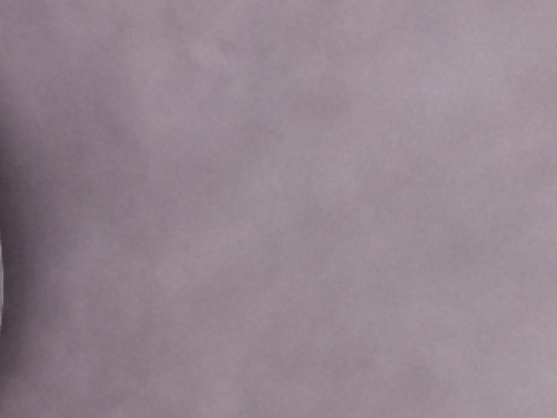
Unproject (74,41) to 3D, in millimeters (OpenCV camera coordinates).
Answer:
(-42, -35, 184)

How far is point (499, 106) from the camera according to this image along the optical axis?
0.588 feet

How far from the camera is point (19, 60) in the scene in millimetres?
185

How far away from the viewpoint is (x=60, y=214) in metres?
0.19

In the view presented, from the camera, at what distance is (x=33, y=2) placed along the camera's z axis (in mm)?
183

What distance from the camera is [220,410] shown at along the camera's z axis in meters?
0.19

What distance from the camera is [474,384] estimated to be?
18.7 cm

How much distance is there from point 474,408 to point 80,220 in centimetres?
9.1

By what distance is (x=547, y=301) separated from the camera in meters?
0.18

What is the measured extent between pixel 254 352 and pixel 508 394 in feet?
0.17

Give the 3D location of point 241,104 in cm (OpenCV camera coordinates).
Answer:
(-0.8, -2.1, 18.3)

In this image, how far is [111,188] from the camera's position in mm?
187

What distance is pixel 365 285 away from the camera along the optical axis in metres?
0.19

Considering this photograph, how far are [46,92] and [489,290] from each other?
0.326ft

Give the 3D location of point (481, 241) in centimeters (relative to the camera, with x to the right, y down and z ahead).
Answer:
(4.0, 0.7, 18.3)
